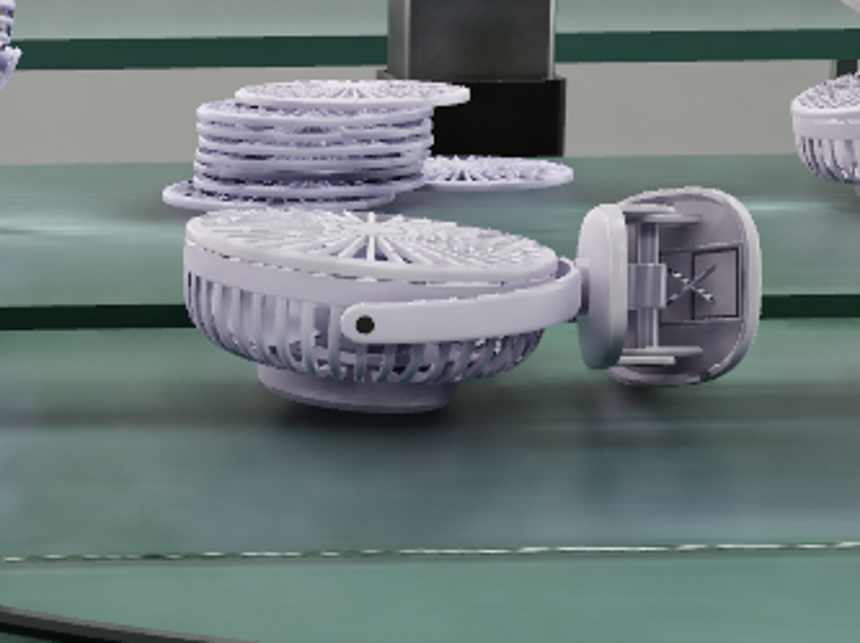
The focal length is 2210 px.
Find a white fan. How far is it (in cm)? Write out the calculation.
Pixel: (662, 256)
Opposite edges: (206, 337), (761, 278)
Apparent span = √((761 − 206)² + (337 − 278)²) = 558 px
Real span ≈ 20.1 cm
Distance from the camera = focal length × real span ÷ apparent span = 2210 × 20.1 ÷ 558 = 79.6 cm
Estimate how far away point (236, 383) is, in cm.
88.2
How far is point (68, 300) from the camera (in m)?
1.003
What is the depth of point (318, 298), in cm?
76.9
